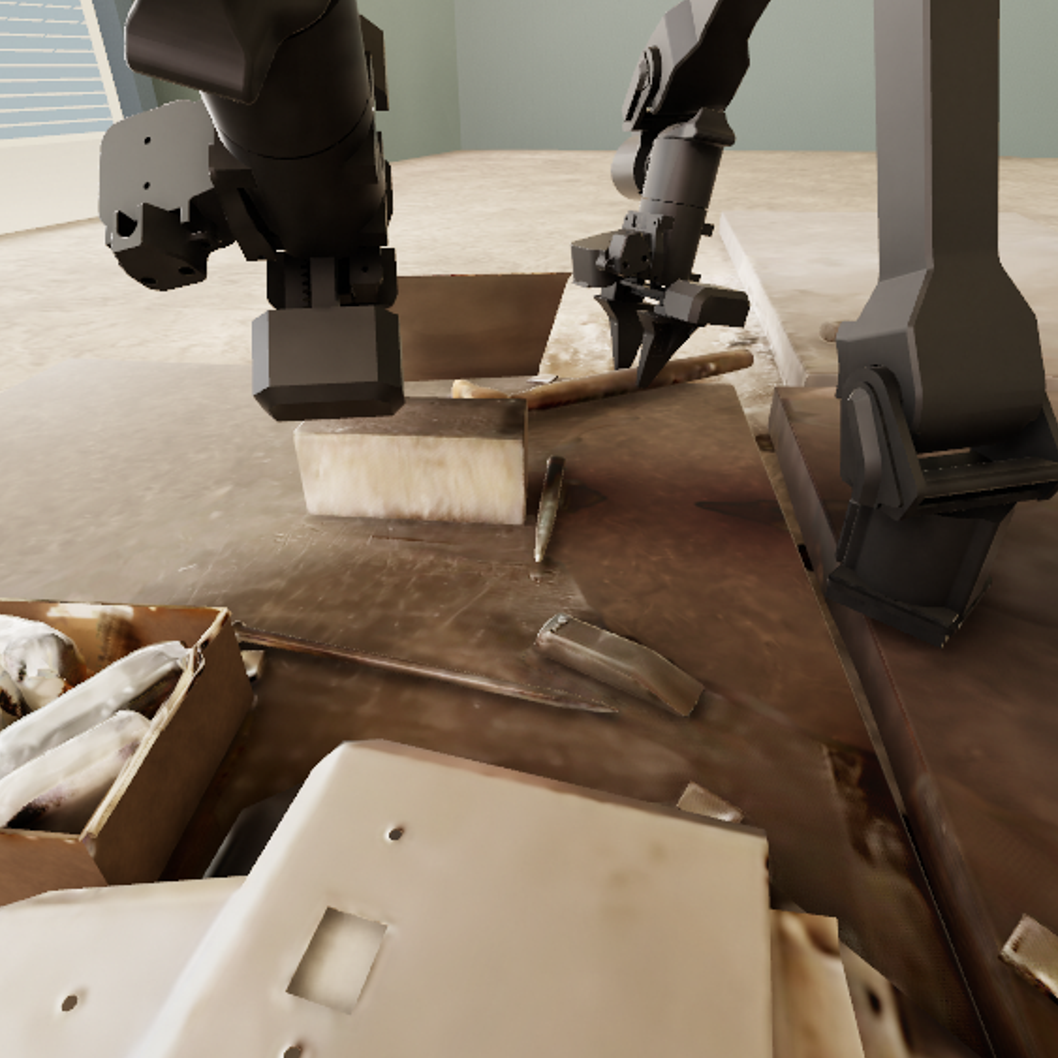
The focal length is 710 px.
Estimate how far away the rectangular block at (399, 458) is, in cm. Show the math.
Real size ~ 15.6 cm
Endpoints: (297, 456), (527, 461)
Size in the image = sqrt((527 - 297)**2 + (461 - 456)**2) = 230 px
Depth = focal length * real size / size in the image = 710 * 15.6 / 230 = 48.2 cm
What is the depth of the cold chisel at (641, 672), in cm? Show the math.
Real size ~ 8.3 cm
Endpoints: (541, 628), (698, 697)
Size in the image = sqrt((698 - 541)**2 + (697 - 628)**2) = 171 px
Depth = focal length * real size / size in the image = 710 * 8.3 / 171 = 34.5 cm
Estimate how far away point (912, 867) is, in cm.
26.6
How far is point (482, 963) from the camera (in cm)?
20.1
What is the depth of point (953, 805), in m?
0.288
